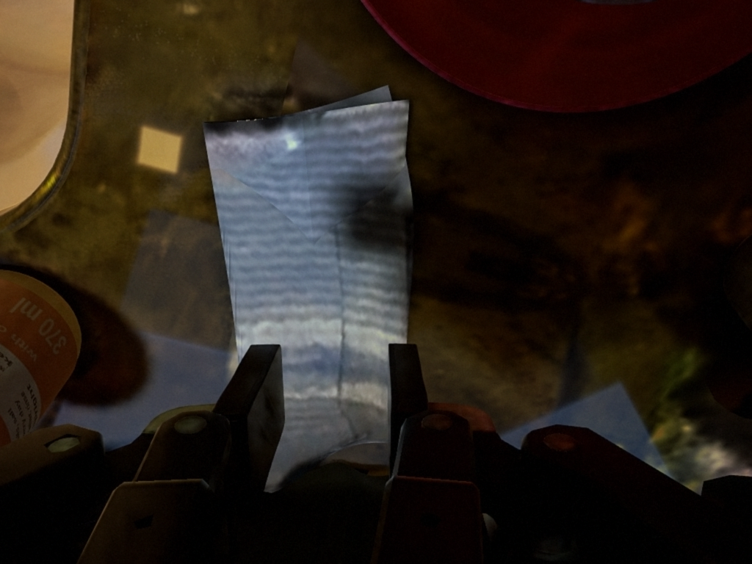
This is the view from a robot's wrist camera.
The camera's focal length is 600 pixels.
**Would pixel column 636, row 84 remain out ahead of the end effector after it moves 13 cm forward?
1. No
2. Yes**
1. No

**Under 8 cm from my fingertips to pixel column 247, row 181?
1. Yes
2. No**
2. No

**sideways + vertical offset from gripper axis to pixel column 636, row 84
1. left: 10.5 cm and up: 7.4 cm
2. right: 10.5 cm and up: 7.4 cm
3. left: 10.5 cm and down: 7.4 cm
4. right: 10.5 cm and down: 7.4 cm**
2. right: 10.5 cm and up: 7.4 cm

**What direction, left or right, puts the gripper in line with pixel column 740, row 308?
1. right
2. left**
1. right

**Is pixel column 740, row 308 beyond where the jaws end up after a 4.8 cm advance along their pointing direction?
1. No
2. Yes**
2. Yes

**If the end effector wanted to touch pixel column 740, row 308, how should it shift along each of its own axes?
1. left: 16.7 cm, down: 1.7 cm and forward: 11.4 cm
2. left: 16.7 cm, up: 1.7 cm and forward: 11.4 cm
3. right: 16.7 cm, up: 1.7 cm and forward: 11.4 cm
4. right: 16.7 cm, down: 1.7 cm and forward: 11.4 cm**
4. right: 16.7 cm, down: 1.7 cm and forward: 11.4 cm

